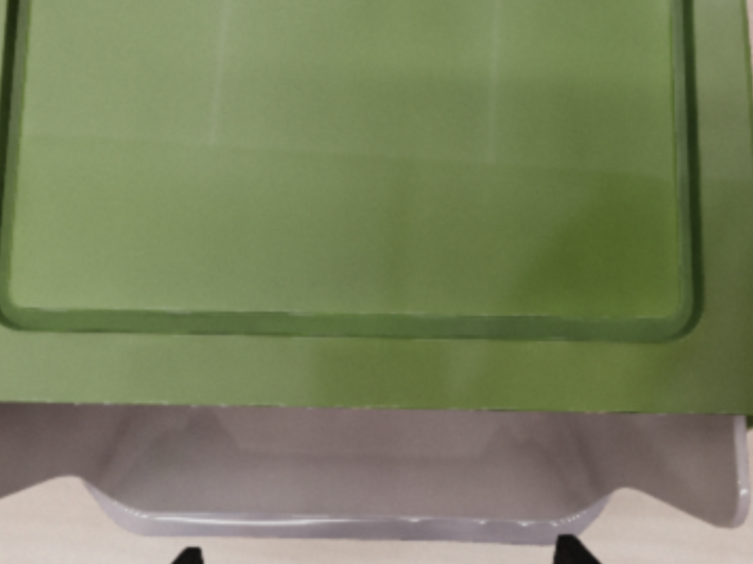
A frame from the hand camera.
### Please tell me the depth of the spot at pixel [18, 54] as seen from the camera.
10.5cm

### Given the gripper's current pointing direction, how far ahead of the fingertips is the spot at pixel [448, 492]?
3.5cm

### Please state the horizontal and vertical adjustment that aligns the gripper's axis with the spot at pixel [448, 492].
Right by 2.0cm, then down by 2.1cm

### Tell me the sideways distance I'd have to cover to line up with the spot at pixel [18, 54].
Left by 6.4cm

